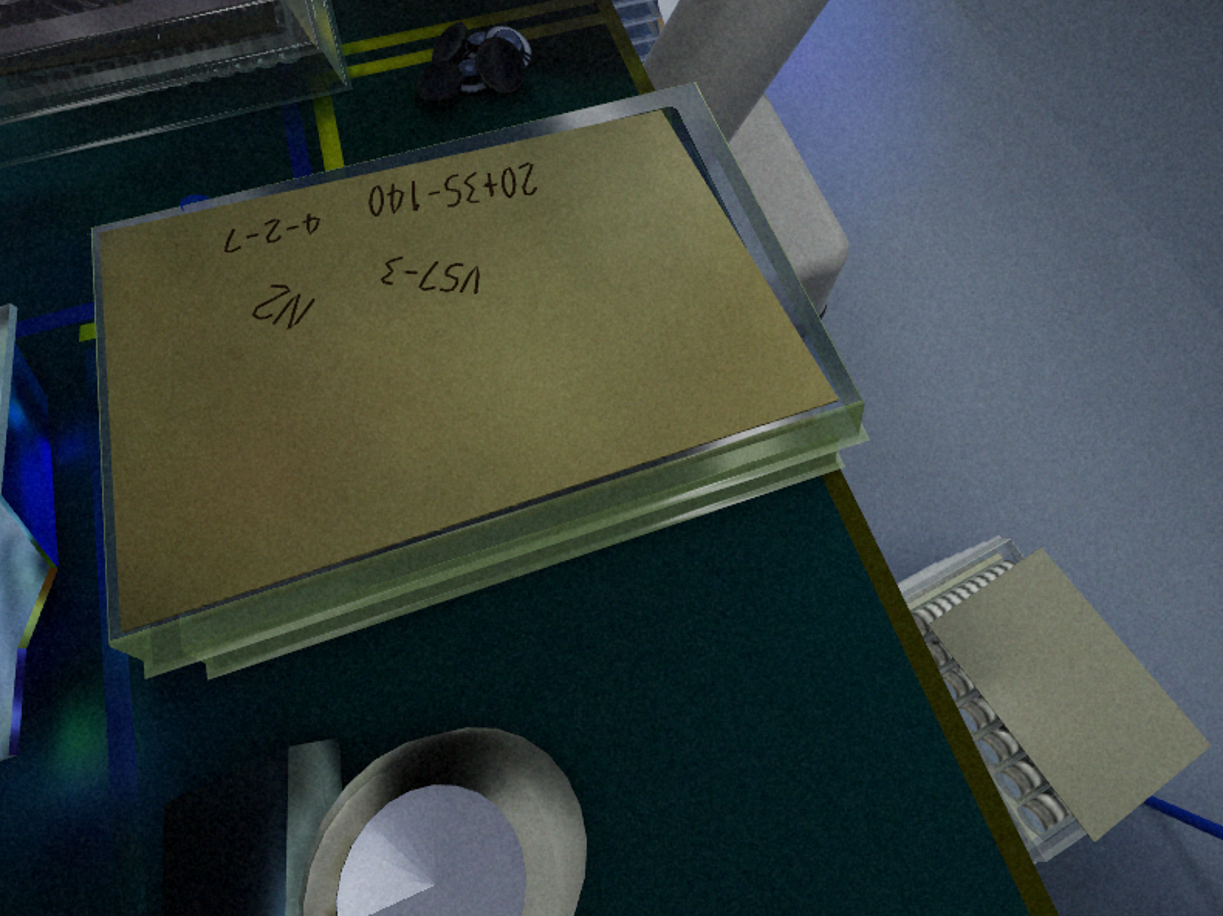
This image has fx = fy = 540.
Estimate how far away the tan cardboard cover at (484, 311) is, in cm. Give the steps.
Real size: about 34.9 cm
Opposite edges: (109, 433), (735, 230)
Apparent size = sqrt((735 - 109)^2 + (433 - 230)^2) = 658 px
Distance = focal length * real size / apparent size = 540 * 34.9 / 658 = 28.6 cm
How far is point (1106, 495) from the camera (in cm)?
115.6
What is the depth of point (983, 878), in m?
0.287
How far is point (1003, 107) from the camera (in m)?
1.510
